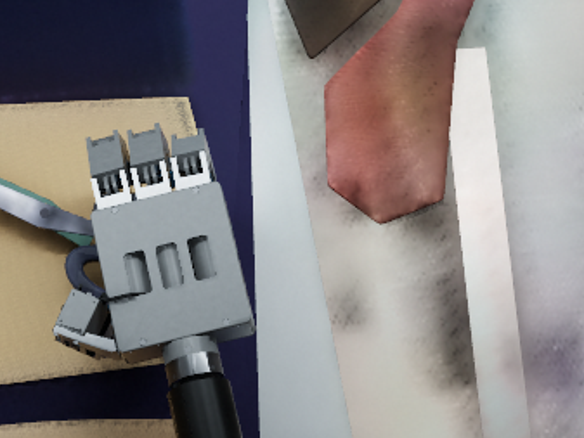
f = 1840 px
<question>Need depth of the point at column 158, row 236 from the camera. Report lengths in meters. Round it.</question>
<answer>1.4 m</answer>
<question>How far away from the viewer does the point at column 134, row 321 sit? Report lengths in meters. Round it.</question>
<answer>1.3 m</answer>
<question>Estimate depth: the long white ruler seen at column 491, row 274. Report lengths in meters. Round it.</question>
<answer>1.6 m</answer>
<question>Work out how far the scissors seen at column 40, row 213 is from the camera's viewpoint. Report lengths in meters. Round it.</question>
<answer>1.5 m</answer>
